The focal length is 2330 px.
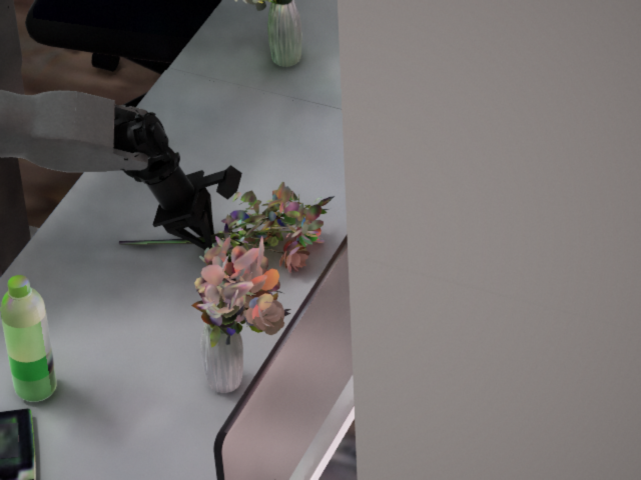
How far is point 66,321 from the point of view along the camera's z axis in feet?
11.399

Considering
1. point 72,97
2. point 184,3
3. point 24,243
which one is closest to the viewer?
point 72,97

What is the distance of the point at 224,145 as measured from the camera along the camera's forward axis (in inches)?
148.70

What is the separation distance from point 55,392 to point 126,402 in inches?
4.22

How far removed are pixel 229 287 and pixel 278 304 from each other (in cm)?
7.3

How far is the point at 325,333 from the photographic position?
3182mm

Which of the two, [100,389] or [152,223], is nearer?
[100,389]

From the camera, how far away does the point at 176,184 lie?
3483 millimetres

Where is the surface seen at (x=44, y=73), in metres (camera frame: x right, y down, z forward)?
(-0.615, -0.372, 5.201)

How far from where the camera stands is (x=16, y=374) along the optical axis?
331.3cm

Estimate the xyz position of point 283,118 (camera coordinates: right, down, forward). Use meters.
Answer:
(-0.060, -0.199, 3.825)

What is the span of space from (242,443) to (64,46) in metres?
1.740

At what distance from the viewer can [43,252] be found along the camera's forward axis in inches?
141.53

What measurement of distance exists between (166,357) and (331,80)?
701 mm

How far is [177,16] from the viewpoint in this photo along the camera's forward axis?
14.842 feet

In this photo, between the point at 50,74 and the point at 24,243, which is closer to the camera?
the point at 24,243

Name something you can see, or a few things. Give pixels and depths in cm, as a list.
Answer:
- green drink bottle (34, 373): 330.4 cm
- light green ribbed vase (281, 29): 387.7 cm

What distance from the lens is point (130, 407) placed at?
3.333 meters
